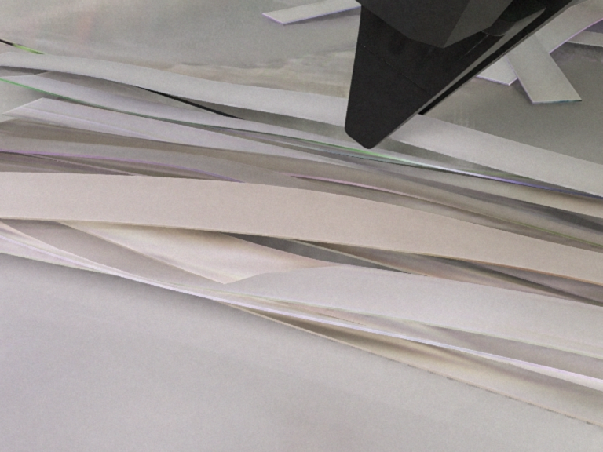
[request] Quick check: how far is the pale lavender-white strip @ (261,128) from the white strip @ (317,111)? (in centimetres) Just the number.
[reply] 2.1
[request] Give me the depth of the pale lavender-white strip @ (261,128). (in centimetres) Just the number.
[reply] 32.6
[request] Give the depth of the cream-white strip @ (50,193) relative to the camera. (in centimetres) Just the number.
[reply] 25.0
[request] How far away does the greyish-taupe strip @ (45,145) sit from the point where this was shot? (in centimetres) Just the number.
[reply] 29.5
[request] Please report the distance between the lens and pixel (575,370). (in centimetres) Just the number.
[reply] 21.0
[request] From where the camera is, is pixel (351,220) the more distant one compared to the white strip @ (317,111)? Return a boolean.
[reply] false
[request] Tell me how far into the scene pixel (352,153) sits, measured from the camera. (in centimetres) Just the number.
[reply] 31.6
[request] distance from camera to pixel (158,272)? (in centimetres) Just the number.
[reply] 23.7
